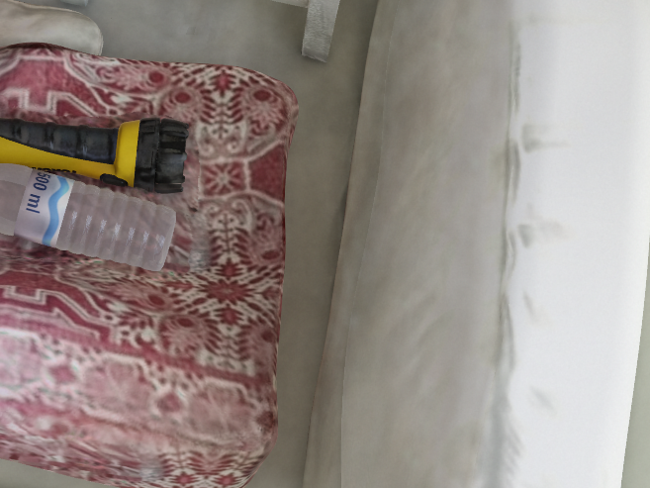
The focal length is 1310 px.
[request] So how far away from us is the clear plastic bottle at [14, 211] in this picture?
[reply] Close to 1086 millimeters.
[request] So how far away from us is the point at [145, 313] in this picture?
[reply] Close to 1068 millimeters.
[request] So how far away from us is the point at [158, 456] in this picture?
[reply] Close to 1056 millimeters.
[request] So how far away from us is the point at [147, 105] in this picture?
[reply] Close to 1193 millimeters.
